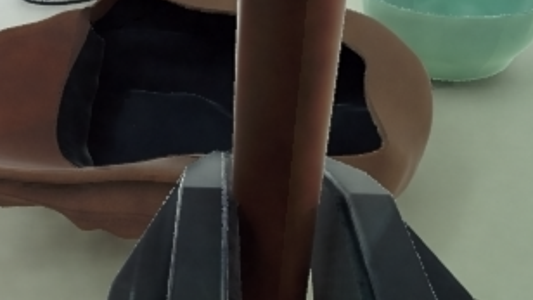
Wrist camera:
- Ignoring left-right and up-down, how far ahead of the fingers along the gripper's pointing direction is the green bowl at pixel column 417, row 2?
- Close to 0.373 metres.
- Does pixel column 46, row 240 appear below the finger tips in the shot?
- Yes.
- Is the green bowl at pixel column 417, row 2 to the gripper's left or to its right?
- Hmm, right.
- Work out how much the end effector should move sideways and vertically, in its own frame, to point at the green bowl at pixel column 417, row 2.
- You'd move 0.157 metres to the right and 0.086 metres down.
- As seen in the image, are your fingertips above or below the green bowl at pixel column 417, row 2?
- The fingertips appear below the green bowl at pixel column 417, row 2 in the image.
